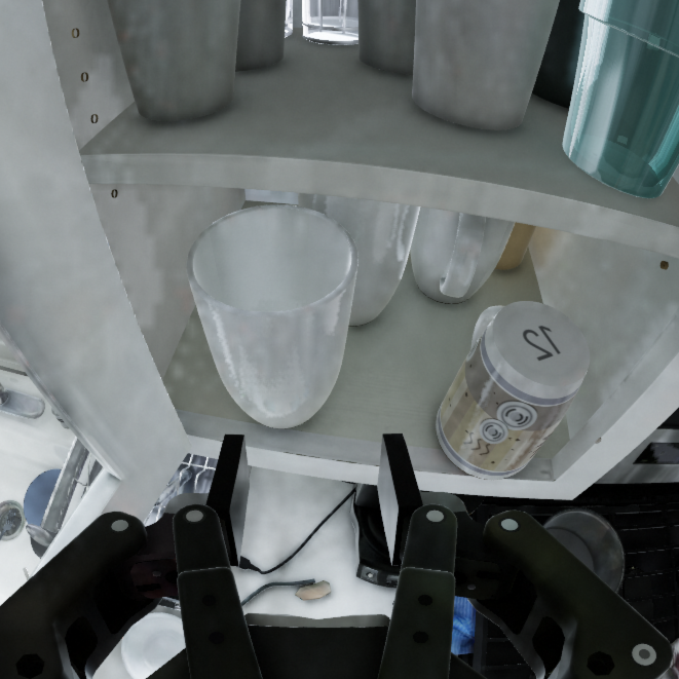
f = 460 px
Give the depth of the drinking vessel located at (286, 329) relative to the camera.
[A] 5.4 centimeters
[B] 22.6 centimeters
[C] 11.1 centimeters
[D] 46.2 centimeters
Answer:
[B]
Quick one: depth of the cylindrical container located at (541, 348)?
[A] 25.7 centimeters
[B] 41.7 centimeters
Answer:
[A]
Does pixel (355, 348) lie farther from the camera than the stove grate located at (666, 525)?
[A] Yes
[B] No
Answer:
[B]
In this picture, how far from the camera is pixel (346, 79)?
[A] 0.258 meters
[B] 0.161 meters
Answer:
[A]
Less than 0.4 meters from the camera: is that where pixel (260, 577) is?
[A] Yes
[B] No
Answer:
[B]
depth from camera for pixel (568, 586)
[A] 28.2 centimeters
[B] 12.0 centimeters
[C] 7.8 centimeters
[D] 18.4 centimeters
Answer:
[C]
